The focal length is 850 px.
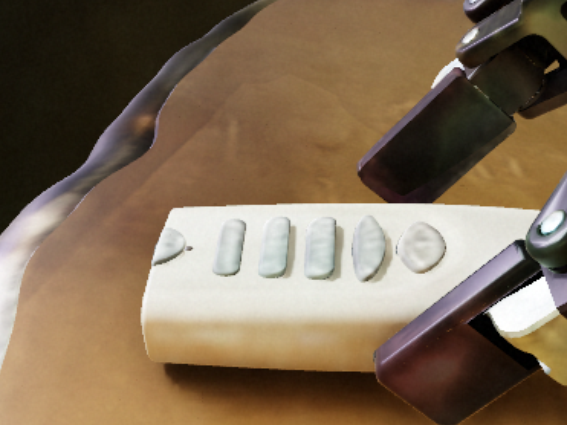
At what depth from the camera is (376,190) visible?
0.771ft

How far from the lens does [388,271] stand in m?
0.192

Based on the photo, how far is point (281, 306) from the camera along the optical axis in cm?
18.3

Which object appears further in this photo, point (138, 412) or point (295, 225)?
point (295, 225)

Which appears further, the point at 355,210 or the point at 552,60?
the point at 552,60

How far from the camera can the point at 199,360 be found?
0.190m

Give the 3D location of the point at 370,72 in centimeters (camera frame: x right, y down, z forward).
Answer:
(3.5, -5.6, 35.3)

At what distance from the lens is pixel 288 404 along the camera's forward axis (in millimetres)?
188

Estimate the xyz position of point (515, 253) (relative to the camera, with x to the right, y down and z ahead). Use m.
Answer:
(0.040, 0.007, 0.150)

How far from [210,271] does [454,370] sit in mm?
61

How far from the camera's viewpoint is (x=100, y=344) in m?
0.205

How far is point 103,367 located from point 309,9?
0.267 meters

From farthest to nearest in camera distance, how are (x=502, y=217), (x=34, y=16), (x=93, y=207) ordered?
(x=34, y=16), (x=93, y=207), (x=502, y=217)

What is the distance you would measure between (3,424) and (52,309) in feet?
0.136

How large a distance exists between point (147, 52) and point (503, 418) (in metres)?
0.920

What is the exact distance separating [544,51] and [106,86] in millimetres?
850

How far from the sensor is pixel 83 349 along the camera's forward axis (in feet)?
0.668

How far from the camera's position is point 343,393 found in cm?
19.1

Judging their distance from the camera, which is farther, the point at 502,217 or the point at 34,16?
the point at 34,16

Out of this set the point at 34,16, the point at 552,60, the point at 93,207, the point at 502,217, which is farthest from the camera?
the point at 34,16

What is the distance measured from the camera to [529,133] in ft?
0.996

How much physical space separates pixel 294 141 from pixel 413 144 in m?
0.079

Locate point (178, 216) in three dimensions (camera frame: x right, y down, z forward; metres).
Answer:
(-0.027, 0.001, 0.216)
